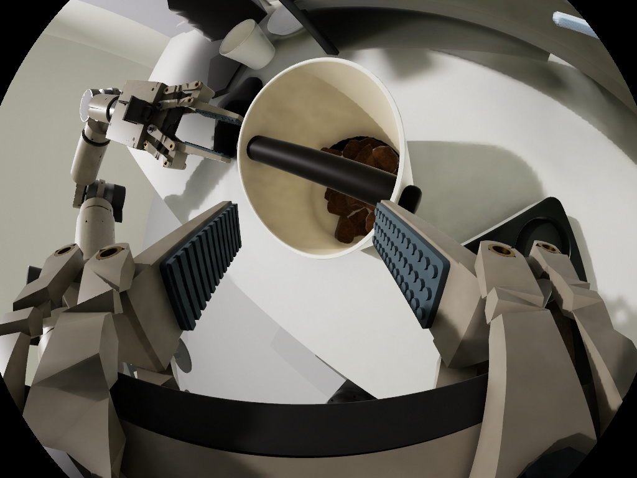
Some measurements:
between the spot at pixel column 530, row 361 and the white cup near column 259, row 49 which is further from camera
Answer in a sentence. The white cup near column 259, row 49, it's more distant.
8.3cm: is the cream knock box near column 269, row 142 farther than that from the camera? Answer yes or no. yes
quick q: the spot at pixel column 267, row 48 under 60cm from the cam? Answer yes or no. yes
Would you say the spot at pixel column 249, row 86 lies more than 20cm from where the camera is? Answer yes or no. yes
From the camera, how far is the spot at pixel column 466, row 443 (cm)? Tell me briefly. Around 1.1cm.
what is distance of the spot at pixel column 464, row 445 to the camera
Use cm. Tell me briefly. Estimated at 1.1cm.
